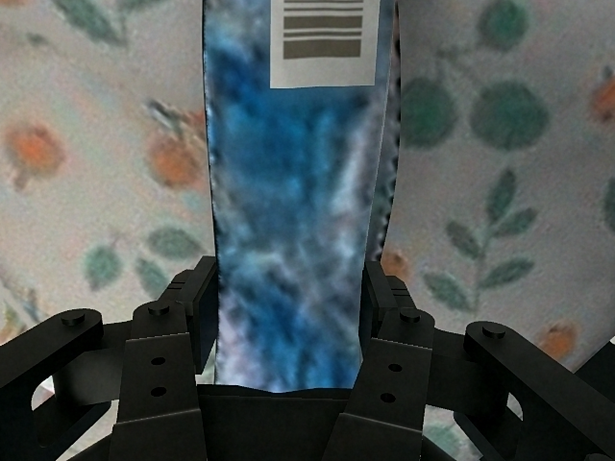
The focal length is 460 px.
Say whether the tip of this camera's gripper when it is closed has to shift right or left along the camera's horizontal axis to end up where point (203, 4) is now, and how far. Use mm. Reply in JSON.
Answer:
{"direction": "left", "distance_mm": 22}

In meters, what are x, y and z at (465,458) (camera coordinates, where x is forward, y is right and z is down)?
(0.267, 0.091, 0.132)

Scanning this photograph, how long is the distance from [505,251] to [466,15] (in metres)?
0.110

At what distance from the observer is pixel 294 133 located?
0.130 m

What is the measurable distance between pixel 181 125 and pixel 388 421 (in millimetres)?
167

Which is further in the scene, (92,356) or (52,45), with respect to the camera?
(52,45)

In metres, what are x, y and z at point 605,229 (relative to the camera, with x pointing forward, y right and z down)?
(0.224, 0.145, -0.001)

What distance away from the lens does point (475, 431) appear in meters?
0.105

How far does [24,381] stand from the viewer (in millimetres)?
87

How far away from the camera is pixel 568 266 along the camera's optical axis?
22.9 cm

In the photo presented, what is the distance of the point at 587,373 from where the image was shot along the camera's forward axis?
0.351m

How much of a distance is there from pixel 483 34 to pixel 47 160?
197mm

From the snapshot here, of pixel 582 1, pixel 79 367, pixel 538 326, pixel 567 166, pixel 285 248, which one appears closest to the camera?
pixel 79 367

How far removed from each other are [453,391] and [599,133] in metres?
0.163

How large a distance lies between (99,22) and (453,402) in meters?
0.191

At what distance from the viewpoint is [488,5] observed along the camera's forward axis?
0.626ft

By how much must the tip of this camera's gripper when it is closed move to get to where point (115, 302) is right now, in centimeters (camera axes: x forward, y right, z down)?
(7.5, -8.9, 1.6)

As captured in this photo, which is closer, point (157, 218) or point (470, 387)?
point (470, 387)

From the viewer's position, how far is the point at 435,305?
23.4 cm

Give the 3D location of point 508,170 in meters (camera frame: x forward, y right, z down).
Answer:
(0.213, 0.093, -0.028)

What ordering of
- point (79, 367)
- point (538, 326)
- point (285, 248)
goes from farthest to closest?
1. point (538, 326)
2. point (285, 248)
3. point (79, 367)

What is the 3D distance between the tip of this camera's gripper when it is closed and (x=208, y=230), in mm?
79

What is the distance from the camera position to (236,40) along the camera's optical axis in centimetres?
12.3

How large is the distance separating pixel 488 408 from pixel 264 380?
0.074m

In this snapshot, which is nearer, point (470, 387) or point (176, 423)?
point (176, 423)

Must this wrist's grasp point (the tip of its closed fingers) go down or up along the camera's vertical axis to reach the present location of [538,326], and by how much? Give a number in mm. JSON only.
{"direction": "down", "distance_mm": 30}

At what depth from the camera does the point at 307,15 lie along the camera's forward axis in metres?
0.121
